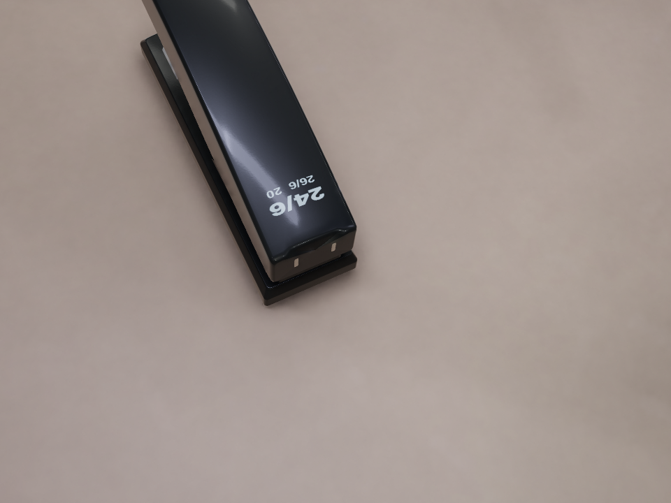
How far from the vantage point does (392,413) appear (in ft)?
0.635

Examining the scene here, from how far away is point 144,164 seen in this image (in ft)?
0.745

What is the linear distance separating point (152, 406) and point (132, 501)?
27mm

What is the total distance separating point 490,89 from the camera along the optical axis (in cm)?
25.5

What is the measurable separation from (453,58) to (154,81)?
0.397ft

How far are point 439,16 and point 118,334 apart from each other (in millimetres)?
186

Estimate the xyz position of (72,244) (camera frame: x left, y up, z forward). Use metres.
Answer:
(0.087, 0.002, 0.211)

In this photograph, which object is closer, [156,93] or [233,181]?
[233,181]

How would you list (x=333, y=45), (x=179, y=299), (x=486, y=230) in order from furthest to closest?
(x=333, y=45) → (x=486, y=230) → (x=179, y=299)

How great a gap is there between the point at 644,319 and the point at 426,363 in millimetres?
79

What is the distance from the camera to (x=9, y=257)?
0.207m

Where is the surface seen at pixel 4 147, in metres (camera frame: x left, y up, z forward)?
(0.117, 0.037, 0.226)

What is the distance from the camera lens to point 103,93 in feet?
0.786

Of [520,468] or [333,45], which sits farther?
[333,45]

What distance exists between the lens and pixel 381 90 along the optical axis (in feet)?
0.822

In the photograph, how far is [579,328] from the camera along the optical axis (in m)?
0.211

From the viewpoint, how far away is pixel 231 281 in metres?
0.209

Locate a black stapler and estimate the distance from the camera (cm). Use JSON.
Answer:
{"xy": [296, 217], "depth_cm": 18.1}
